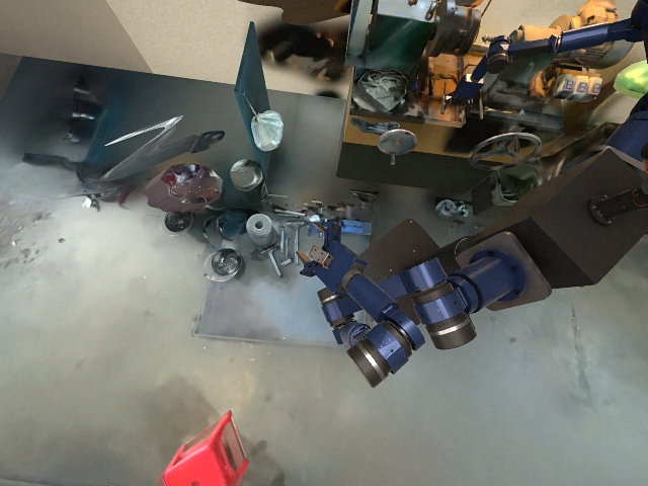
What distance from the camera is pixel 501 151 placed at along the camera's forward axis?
55.66 inches

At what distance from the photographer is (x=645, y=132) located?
0.685 meters

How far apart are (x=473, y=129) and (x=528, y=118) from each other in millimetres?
241

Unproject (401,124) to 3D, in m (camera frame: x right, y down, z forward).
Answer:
(0.406, -0.623, 1.418)

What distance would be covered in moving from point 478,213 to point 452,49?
130.9 centimetres

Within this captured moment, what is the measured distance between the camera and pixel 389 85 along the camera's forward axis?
4.002 feet

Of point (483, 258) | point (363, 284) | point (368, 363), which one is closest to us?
point (368, 363)

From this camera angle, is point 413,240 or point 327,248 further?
point 413,240

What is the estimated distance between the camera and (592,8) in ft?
3.807

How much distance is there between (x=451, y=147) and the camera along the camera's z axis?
1.556 m

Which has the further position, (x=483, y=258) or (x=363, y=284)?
(x=483, y=258)

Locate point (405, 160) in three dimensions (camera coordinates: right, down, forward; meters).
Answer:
(0.558, -0.564, 1.851)

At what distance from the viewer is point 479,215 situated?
7.026 feet

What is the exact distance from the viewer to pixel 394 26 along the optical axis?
1.073 metres

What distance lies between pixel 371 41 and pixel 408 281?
1.100m

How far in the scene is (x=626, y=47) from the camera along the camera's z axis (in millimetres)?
1202

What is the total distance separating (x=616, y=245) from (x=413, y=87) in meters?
1.053
